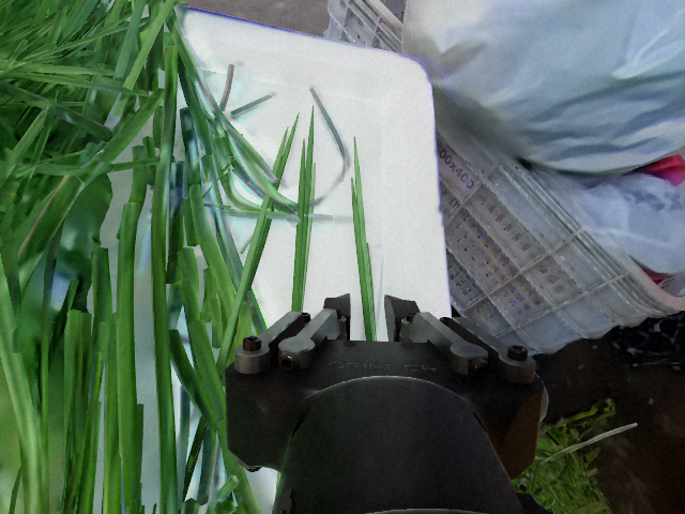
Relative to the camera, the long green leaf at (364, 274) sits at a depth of 9.7 inches.
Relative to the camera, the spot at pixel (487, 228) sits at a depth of 21.2 inches.
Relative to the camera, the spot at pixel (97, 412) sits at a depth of 6.8 inches.
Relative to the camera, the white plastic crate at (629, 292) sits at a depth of 16.7 inches.
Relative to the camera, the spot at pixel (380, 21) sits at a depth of 20.4 inches.
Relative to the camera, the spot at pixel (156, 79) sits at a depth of 10.5 inches.
